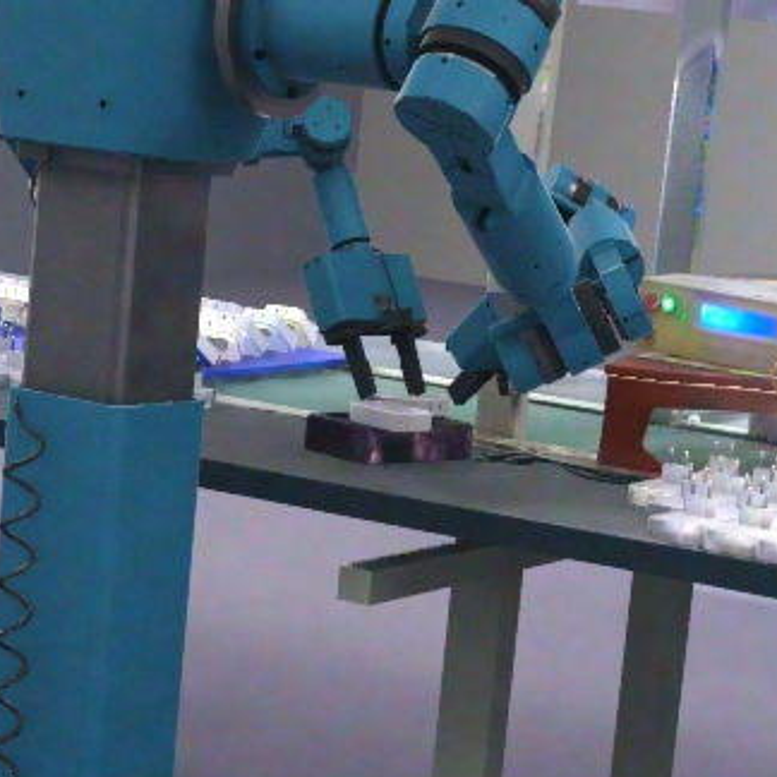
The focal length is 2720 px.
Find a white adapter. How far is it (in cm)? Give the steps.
Pixel: (389, 413)
Endpoints: (350, 416), (431, 416)
Span in the image = 431 - 350 = 81 px
Actual span ≈ 9.2 cm
Distance from the camera = focal length × actual span / span in the image = 2720 × 9.2 / 81 = 308.9 cm
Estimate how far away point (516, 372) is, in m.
2.625
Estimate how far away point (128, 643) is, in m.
2.592
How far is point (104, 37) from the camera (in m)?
2.454
